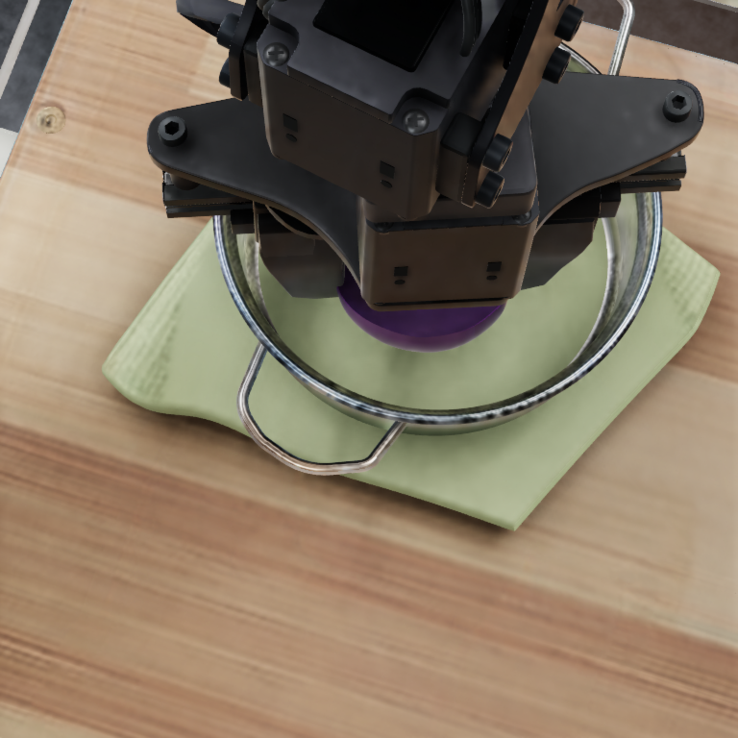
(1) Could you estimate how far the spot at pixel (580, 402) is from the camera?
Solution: 0.42m.
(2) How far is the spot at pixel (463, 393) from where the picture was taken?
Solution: 0.42m.
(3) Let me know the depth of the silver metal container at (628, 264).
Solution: 0.42m.
